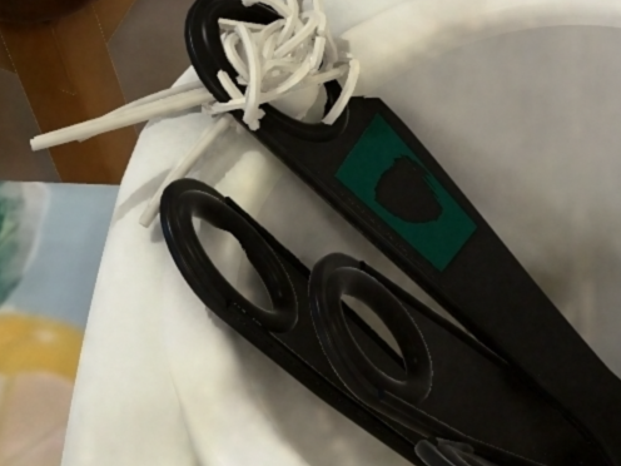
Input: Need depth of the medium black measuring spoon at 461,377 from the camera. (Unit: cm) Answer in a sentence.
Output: Its depth is about 27.6 cm.
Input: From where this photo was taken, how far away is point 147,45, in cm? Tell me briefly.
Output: Around 148.4 cm.
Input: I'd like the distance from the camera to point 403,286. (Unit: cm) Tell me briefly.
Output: Depth: 32.4 cm.
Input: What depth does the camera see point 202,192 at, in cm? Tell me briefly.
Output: Depth: 26.8 cm.
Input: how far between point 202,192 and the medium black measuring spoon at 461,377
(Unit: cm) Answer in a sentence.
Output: It comes to 4.9 cm.
